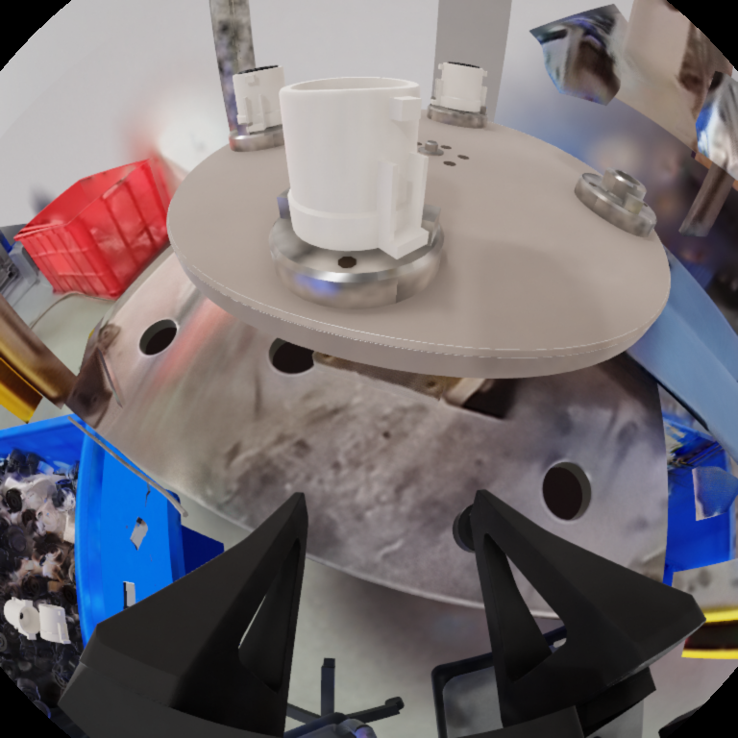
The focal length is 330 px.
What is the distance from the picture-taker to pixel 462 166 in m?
0.155

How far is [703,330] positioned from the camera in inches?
8.08

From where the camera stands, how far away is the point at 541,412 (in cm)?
20.9

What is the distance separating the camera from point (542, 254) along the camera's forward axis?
0.108 m

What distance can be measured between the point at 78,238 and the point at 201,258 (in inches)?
57.21

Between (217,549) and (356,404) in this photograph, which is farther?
(217,549)

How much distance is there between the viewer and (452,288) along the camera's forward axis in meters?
0.095

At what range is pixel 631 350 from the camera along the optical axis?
5.33 inches

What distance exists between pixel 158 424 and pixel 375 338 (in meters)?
0.200

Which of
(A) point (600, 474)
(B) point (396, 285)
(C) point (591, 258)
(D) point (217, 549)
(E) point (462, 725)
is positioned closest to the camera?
(B) point (396, 285)

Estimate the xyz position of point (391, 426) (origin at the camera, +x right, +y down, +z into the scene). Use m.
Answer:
(0.014, 0.036, 0.205)

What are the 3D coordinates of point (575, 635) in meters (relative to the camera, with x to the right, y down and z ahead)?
(0.038, 0.049, 0.037)

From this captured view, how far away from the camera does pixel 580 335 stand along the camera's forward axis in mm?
86

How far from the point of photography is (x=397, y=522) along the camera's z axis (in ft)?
0.561

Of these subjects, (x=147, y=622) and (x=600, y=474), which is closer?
(x=147, y=622)

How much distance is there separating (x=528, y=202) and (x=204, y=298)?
270 millimetres

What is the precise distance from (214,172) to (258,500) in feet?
0.654
